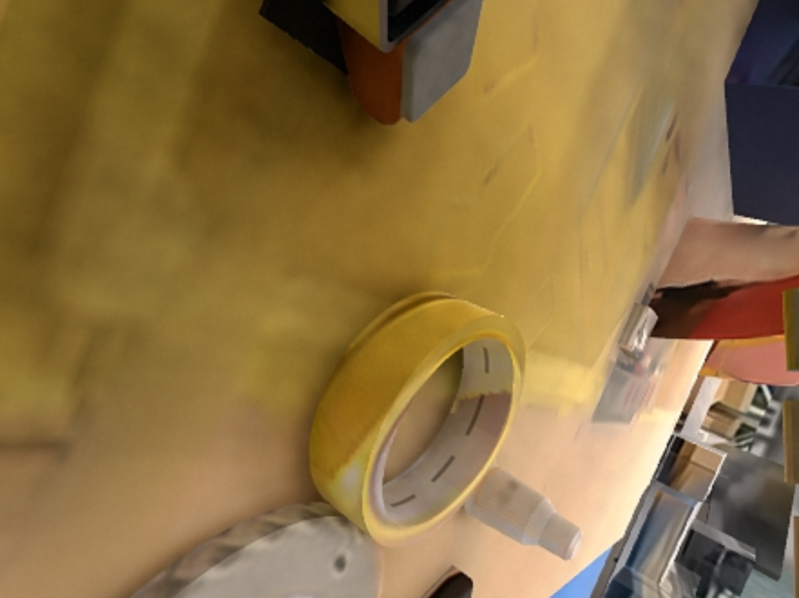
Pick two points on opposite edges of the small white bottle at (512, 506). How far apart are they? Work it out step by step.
Actual size ≈ 2.9 cm
Endpoints: (497, 530), (527, 485)
Size in pixels = √((527 - 497)² + (530 - 485)²) = 54 px
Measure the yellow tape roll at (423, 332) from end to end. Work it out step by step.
Actual size ≈ 8.0 cm
Endpoints: (358, 527), (471, 302)
Size in pixels = √((471 - 358)² + (527 - 302)²) = 252 px
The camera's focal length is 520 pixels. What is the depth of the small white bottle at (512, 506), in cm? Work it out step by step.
Distance from the camera = focal length × actual size / size in pixels = 520 × 2.9 / 54 = 27.9 cm
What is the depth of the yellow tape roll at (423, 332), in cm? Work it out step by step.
Distance from the camera = focal length × actual size / size in pixels = 520 × 8.0 / 252 = 16.5 cm
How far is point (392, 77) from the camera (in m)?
0.112
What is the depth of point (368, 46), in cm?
10.9
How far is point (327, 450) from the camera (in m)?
0.162
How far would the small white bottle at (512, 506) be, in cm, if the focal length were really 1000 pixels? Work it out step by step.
Distance from the camera = focal length × actual size / size in pixels = 1000 × 2.9 / 54 = 53.7 cm
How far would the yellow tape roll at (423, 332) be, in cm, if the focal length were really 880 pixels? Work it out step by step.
Distance from the camera = focal length × actual size / size in pixels = 880 × 8.0 / 252 = 27.9 cm
